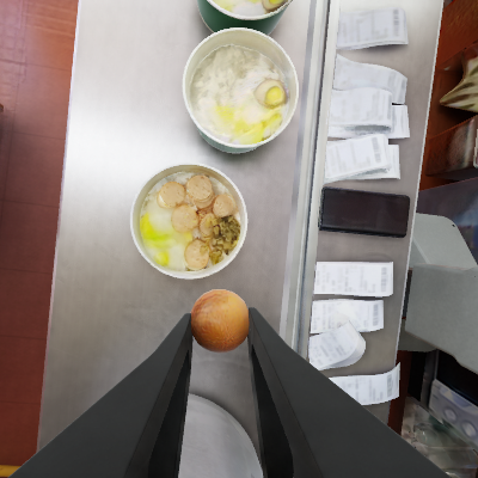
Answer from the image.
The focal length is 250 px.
Q1. For my lab report, what is the width of the ticket at (353, 163)?
A1. roughly 2.4 inches

Q2. Would the white order ticket at (382, 25) go between two walls 1.6 inches apart?
A2. no

Q3. I'm about to grab the fish ball at (224, 319). How wide is it?
A3. roughly 0.9 inches

